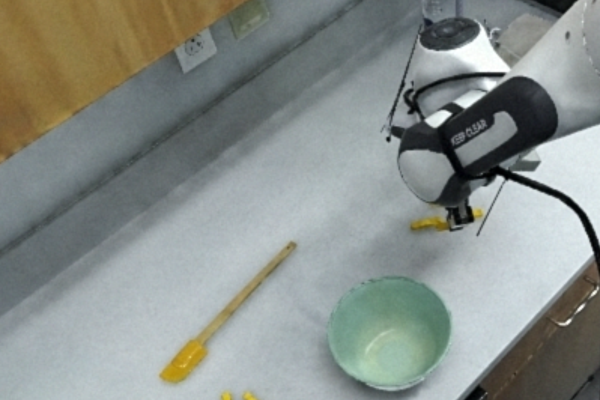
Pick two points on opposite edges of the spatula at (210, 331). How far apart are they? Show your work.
Real size ≈ 28.8 cm
Edges: (167, 381), (292, 240)
Size in the image = sqrt((292 - 167)^2 + (381 - 240)^2) = 188 px
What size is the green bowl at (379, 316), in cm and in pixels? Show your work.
Real size ≈ 16.7 cm
Edges: (347, 374), (432, 288)
Size in the image = sqrt((432 - 347)^2 + (374 - 288)^2) = 121 px
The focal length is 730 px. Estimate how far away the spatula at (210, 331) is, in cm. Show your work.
Distance = focal length * real size / size in the image = 730 * 28.8 / 188 = 111.8 cm
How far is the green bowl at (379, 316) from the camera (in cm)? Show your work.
Distance = focal length * real size / size in the image = 730 * 16.7 / 121 = 100.8 cm
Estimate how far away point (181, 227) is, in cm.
120.9
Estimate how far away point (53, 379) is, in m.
1.063
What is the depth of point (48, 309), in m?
1.137
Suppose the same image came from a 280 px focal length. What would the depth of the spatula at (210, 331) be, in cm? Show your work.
Distance = focal length * real size / size in the image = 280 * 28.8 / 188 = 42.9 cm
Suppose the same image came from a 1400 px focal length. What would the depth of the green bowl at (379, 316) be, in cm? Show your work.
Distance = focal length * real size / size in the image = 1400 * 16.7 / 121 = 193.2 cm
